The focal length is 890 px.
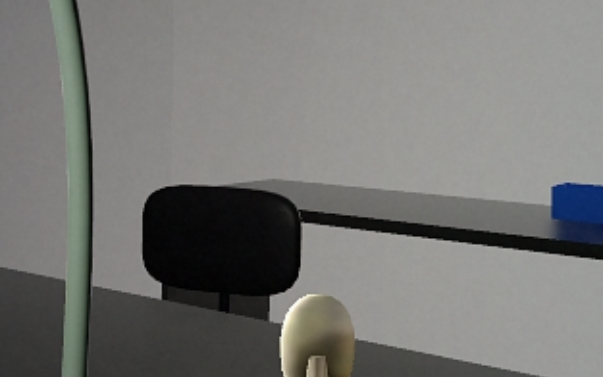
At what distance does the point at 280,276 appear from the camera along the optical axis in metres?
1.92

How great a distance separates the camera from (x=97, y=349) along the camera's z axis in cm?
111.0

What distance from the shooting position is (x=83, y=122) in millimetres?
408

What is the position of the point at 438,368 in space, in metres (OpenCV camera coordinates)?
(0.164, 0.217, 1.067)

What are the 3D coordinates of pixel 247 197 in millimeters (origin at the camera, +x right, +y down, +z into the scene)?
(-117, 19, 1928)

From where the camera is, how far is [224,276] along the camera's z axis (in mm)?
1959

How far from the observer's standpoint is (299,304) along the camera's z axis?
0.368 feet

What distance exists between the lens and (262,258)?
6.323 feet

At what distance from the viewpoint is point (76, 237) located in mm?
414

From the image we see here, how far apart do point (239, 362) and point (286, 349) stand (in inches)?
38.51

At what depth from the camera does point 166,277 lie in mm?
2006

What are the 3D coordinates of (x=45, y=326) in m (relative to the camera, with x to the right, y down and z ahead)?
(-0.347, 0.187, 1.208)

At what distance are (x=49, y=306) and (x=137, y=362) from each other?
0.31 metres

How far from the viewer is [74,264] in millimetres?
415

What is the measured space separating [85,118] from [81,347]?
0.352ft
